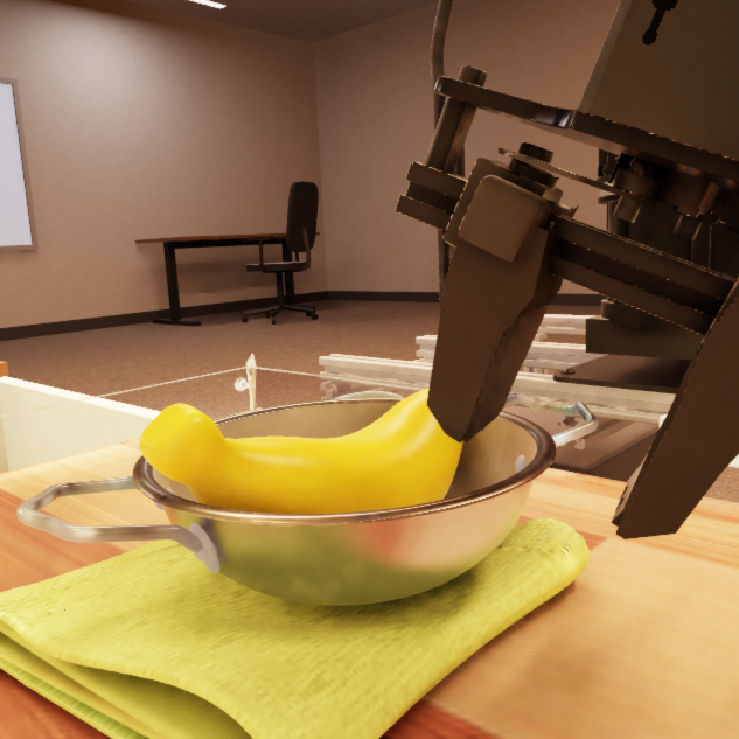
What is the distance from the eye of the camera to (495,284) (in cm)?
13.7

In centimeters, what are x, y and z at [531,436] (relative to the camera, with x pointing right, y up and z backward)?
(3.9, -1.6, -17.2)

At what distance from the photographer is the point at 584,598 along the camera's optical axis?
0.167m

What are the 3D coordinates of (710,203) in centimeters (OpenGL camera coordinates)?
(6.2, 3.0, -13.0)

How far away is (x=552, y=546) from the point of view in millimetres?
167

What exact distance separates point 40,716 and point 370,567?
2.67 inches

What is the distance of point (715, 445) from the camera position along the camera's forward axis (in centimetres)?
12.2

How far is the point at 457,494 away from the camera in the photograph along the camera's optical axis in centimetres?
19.5

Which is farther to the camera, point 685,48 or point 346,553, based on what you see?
point 346,553

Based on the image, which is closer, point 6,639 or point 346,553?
point 346,553

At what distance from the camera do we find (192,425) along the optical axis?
132 mm

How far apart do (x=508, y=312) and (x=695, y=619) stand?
0.081 meters

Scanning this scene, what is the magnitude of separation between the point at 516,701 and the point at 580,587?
4.8 cm

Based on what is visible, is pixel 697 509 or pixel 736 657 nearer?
pixel 736 657

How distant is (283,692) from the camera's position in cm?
11.5

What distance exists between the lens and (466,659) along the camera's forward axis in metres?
0.142
